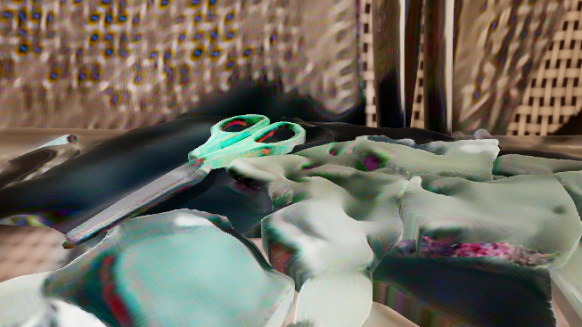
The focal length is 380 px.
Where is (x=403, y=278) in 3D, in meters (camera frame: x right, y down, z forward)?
(0.037, 0.038, 0.126)

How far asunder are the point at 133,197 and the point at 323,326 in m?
0.093

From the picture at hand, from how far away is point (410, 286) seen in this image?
0.123 meters

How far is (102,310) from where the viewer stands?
4.48 inches

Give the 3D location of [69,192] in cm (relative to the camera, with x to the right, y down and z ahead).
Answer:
(-10.4, 1.4, 17.9)

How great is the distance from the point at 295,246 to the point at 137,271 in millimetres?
52

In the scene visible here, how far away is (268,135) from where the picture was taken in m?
0.216

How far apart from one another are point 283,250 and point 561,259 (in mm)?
93

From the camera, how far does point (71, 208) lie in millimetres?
172

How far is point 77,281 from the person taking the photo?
0.405 ft

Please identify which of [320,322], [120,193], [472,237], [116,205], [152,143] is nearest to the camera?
[320,322]

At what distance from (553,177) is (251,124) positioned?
158 mm

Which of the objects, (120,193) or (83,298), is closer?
(83,298)

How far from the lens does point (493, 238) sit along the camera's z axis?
0.127 m

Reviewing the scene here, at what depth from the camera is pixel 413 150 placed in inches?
6.96

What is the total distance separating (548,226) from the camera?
0.132 m

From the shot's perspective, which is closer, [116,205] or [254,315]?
[254,315]

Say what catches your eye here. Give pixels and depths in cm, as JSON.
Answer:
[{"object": "pale green fabric scrap", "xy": [496, 209], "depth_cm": 13.8}, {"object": "crumpled green fabric scrap", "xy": [345, 215], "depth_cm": 14.2}, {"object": "black fabric scrap", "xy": [462, 314], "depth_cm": 11.3}, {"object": "green handled scissors", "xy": [221, 154], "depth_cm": 18.6}]
